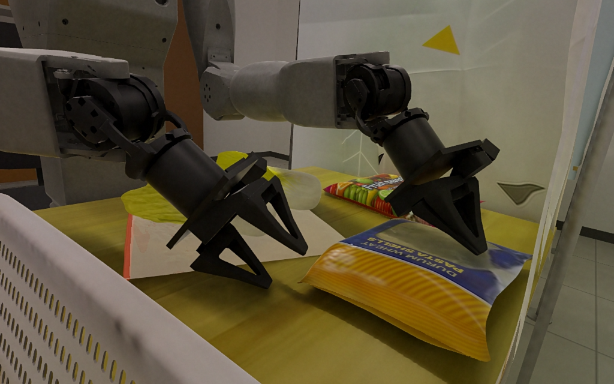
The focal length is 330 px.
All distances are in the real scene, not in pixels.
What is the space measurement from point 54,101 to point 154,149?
124 mm

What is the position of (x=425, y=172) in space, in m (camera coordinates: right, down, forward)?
(0.124, -0.020, 0.344)

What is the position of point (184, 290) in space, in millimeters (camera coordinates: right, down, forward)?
(-123, 100, 333)

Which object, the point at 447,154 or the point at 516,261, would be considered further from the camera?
the point at 516,261

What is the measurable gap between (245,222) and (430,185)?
23.3 cm

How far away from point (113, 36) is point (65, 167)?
0.233 metres

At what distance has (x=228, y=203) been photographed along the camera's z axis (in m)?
0.280

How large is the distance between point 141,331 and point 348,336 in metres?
0.205

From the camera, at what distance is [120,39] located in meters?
0.547

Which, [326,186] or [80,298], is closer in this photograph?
[80,298]

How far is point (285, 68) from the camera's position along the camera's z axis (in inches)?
18.53

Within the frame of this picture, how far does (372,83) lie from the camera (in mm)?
372

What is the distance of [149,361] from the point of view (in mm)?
117

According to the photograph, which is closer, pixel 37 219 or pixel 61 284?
pixel 61 284

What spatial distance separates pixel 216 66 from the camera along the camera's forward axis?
27.25 inches

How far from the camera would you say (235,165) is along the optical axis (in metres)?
0.370

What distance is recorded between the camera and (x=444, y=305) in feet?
0.863
